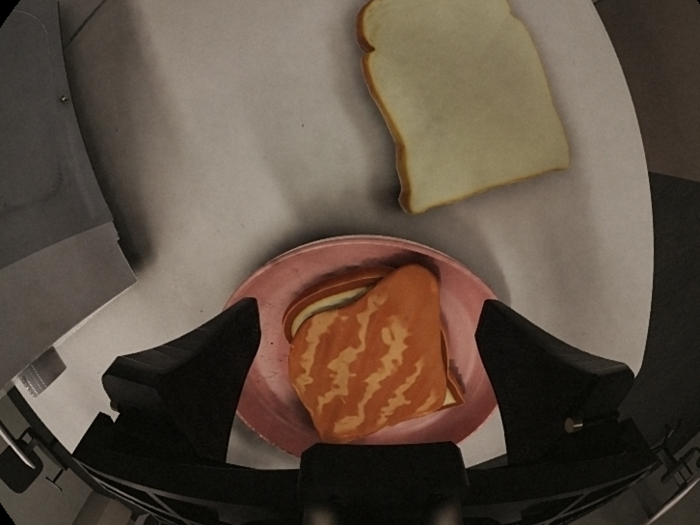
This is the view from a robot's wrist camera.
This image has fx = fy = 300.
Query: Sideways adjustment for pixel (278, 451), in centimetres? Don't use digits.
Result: Left nine centimetres.
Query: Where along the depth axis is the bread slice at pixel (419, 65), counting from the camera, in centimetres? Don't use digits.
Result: Thirteen centimetres.
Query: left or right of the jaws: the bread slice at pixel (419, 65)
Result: Right.
